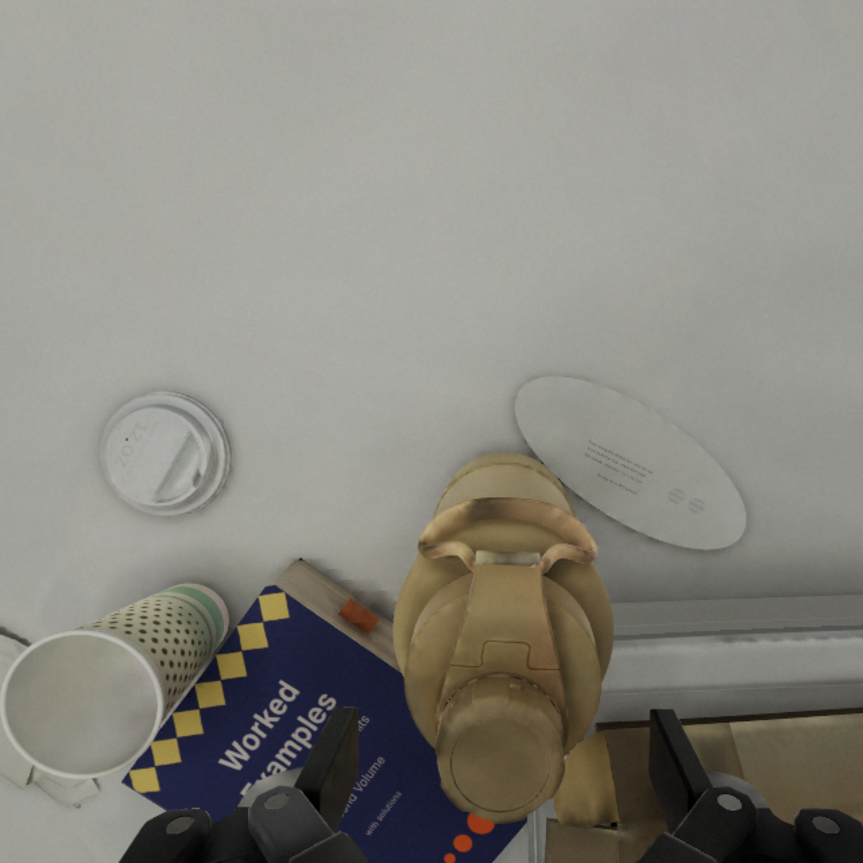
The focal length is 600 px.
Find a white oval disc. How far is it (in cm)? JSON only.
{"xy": [619, 467], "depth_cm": 43.0}
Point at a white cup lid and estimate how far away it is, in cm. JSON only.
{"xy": [167, 430], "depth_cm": 41.1}
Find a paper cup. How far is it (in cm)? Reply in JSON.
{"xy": [158, 643], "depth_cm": 34.8}
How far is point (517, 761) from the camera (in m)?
0.179
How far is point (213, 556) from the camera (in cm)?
43.9
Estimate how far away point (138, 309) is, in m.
0.419
